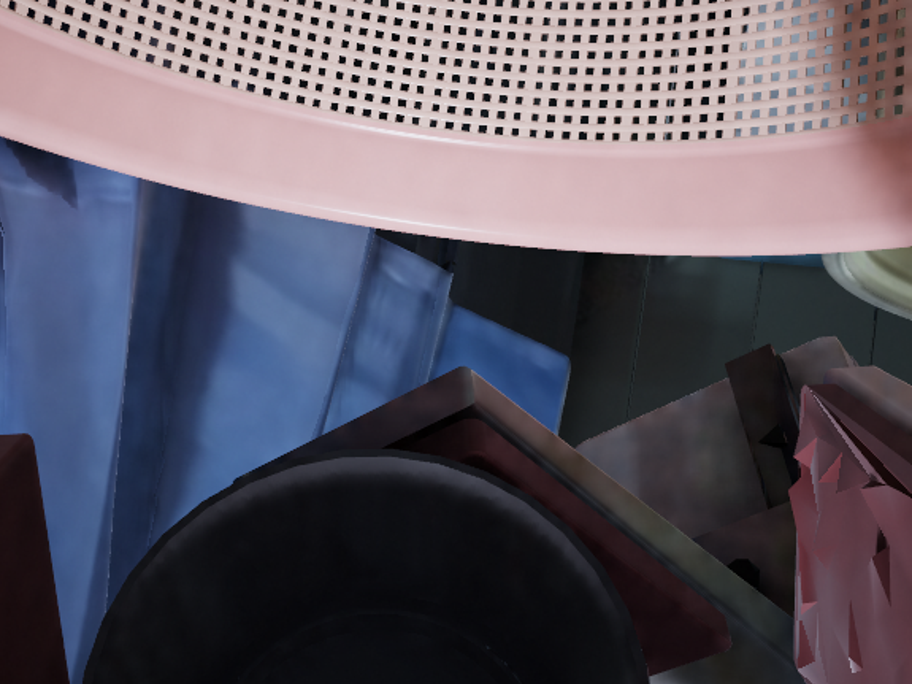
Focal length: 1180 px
Q1. If we only count the gripper's forward direction, how far is the pink colander near [866, 162] from the fingertips?
a: 12 inches b: 21 inches c: 36 inches
A1. a: 12 inches

Q2. If we only count the gripper's forward direction, how far is the spot at pixel [64, 157] from the fingertips?
a: 24 inches b: 8 inches c: 14 inches d: 5 inches
A2. c: 14 inches

Q3. If we only count the gripper's forward direction, how far is the spot at pixel [3, 384] from the fingertips?
a: 2 inches b: 12 inches c: 4 inches d: 7 inches
A3. b: 12 inches

Q4. Guess how far the spot at pixel [319, 614] is from the lens.
a: 5 inches b: 8 inches c: 2 inches d: 4 inches
A4. d: 4 inches

Q5. Do I correct left or right to get aligned with the pink colander near [866, 162]?
a: left b: right
A5. b: right

